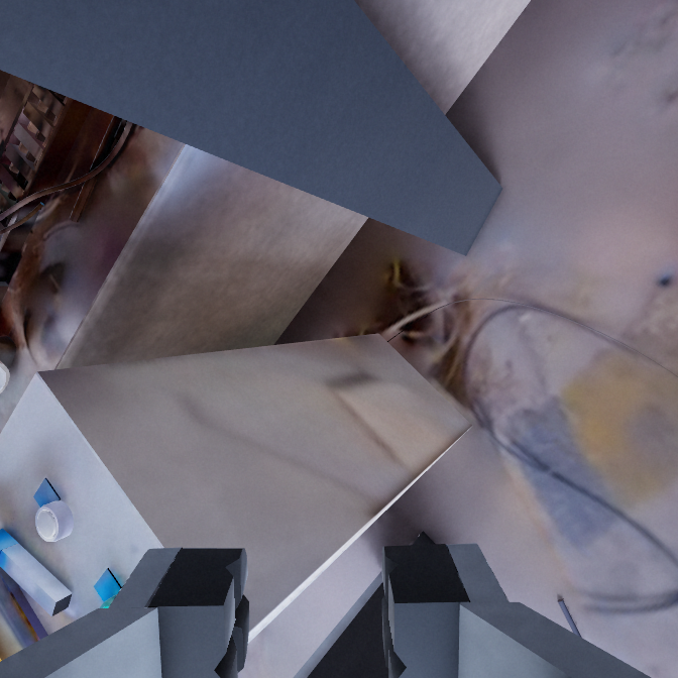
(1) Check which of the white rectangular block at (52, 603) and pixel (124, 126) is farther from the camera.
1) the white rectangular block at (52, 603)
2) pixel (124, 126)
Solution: 2)
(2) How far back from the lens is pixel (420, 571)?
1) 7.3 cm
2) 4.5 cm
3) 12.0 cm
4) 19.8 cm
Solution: 1)
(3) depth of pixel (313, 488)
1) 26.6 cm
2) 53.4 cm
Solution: 2)
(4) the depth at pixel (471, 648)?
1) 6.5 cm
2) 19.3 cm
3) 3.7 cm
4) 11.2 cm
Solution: 1)
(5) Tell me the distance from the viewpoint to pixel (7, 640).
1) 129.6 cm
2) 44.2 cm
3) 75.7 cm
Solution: 2)
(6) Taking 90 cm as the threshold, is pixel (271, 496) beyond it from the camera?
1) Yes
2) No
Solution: 2)
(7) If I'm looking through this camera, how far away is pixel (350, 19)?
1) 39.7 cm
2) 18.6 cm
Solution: 1)
